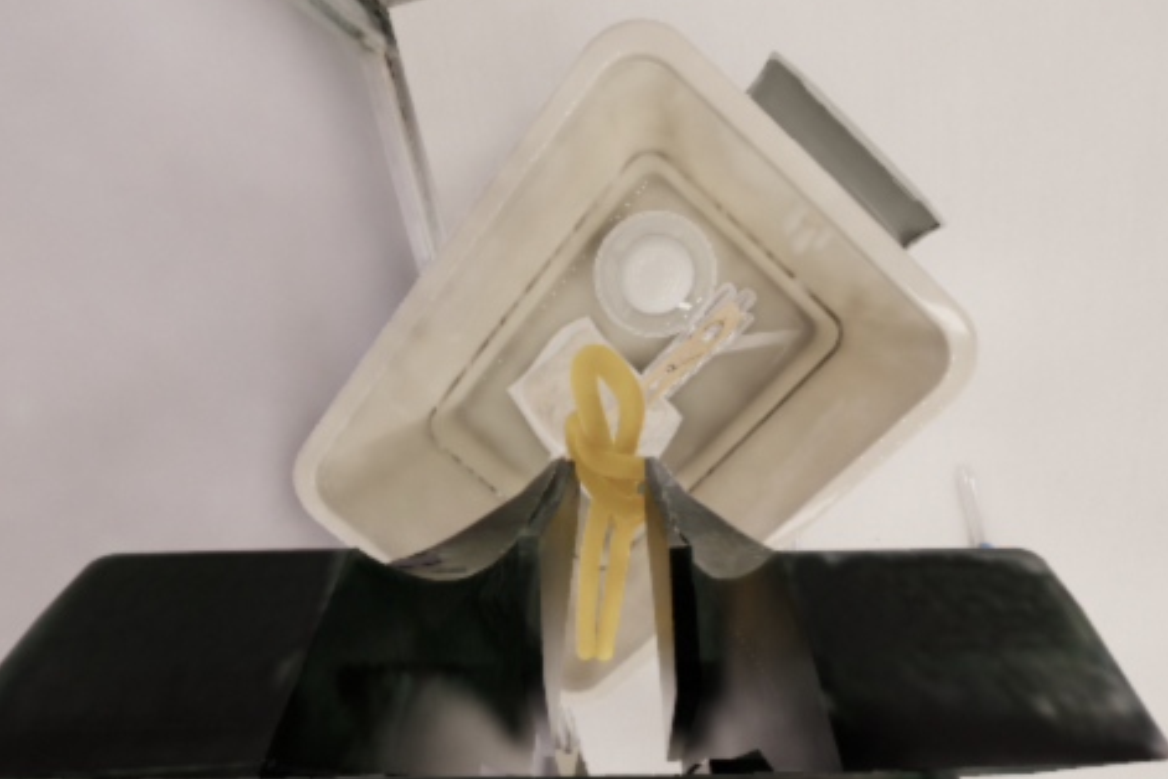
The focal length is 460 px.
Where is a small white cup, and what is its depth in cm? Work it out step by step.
Location: (660, 281)
Endpoints: (655, 235), (655, 312)
Apparent span = 312 − 235 = 77 px
True span ≈ 4.0 cm
Distance = focal length × true span ÷ apparent span = 460 × 4.0 ÷ 77 = 23.9 cm
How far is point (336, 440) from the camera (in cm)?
23.7
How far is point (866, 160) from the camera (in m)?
0.198
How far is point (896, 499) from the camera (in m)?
0.366
